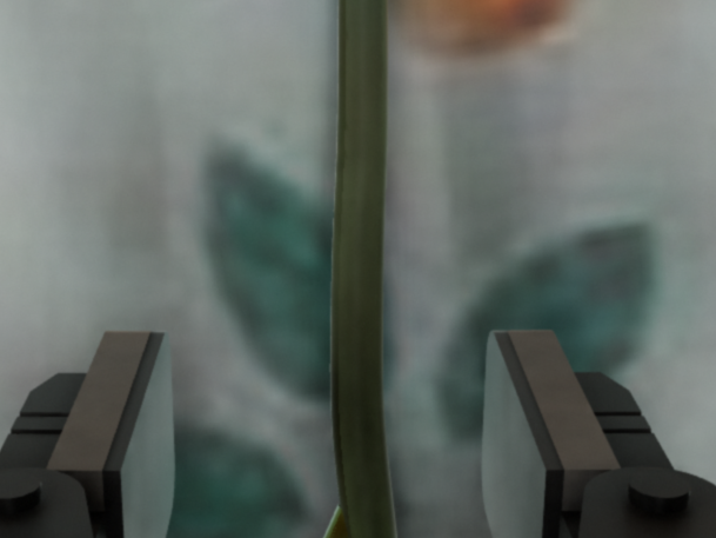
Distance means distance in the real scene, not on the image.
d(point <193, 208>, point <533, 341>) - 5 centimeters.
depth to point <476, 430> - 19 centimeters.
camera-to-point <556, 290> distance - 18 centimeters.
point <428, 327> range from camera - 18 centimeters.
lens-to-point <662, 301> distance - 18 centimeters.
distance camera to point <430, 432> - 19 centimeters.
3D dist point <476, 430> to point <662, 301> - 3 centimeters.
